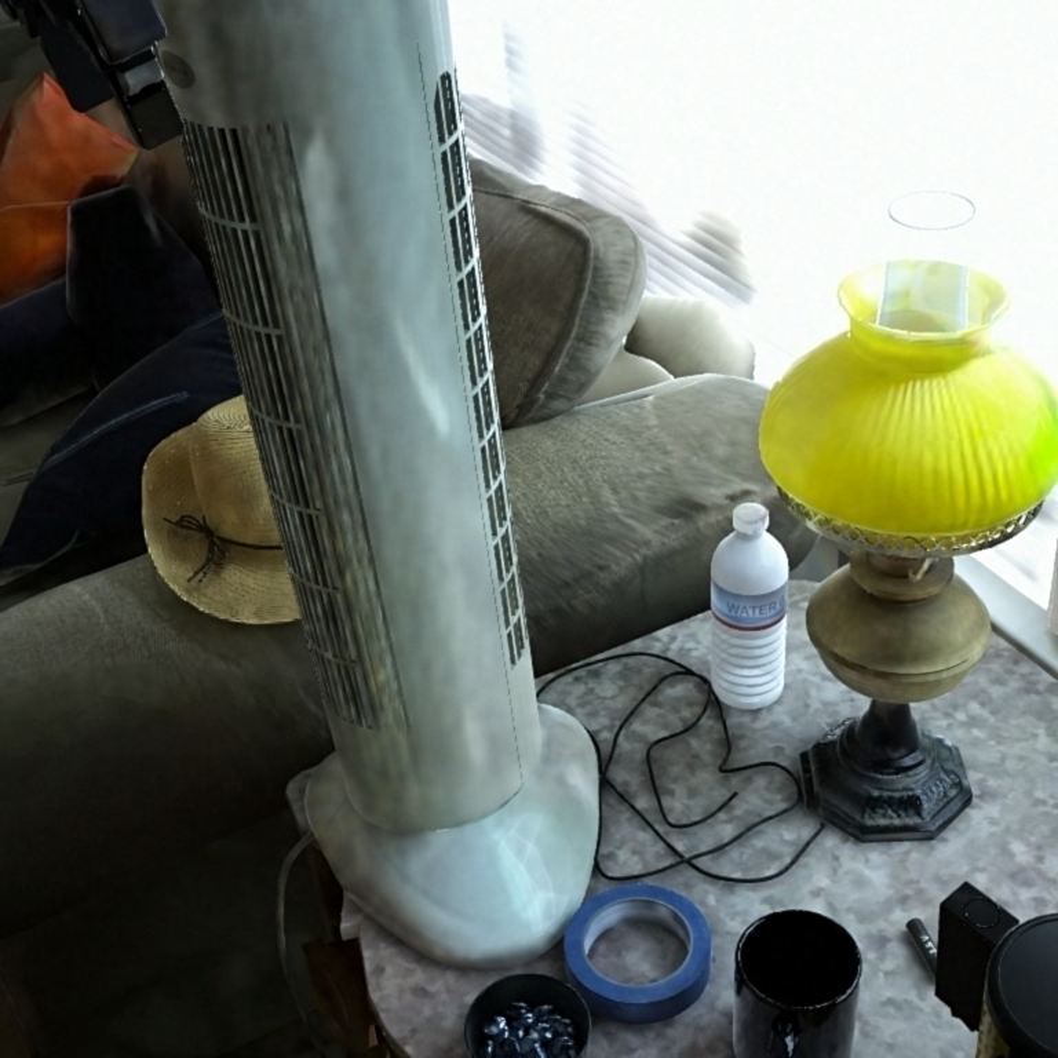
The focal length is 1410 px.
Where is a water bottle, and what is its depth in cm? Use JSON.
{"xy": [754, 663], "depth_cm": 121.5}
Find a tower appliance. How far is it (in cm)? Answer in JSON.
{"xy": [346, 171], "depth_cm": 75.0}
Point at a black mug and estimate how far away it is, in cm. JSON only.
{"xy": [813, 1017], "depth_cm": 89.0}
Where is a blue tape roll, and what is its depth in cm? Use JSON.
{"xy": [646, 1009], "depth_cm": 98.7}
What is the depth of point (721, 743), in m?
1.221
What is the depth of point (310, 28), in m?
0.702
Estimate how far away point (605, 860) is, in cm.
112.4
